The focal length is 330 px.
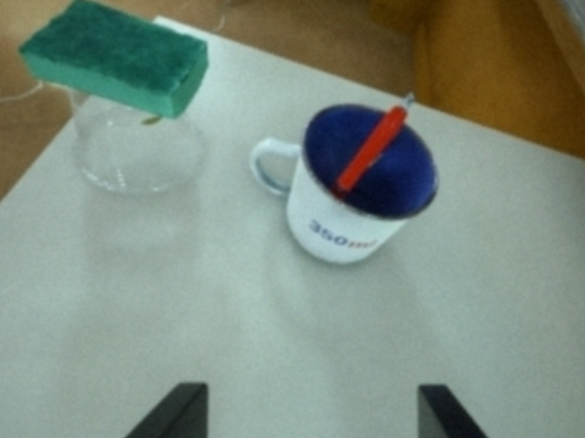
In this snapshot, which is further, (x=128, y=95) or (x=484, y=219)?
(x=484, y=219)

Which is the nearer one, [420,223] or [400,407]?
[400,407]

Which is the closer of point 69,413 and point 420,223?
point 69,413

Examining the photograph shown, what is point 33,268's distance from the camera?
22.8 cm

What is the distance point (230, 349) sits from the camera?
22.3 cm

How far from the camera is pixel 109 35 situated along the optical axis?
0.672 ft

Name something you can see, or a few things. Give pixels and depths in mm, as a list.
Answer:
- green sponge (78, 41): 198 mm
- red pen (389, 128): 225 mm
- clear cup (142, 147): 238 mm

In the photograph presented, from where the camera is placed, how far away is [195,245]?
25.4 cm

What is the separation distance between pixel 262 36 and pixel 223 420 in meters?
1.839

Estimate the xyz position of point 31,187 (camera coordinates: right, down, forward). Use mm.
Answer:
(-180, -23, 254)

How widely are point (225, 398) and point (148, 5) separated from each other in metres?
1.924

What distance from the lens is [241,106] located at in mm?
332

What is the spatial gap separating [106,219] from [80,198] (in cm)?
2.5

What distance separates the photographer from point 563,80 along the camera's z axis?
2.411ft

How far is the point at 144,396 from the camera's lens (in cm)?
20.4

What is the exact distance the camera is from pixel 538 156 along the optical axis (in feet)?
1.291

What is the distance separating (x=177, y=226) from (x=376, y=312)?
166 millimetres

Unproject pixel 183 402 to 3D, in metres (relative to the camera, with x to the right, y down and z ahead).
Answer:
(-0.023, 0.040, 0.075)
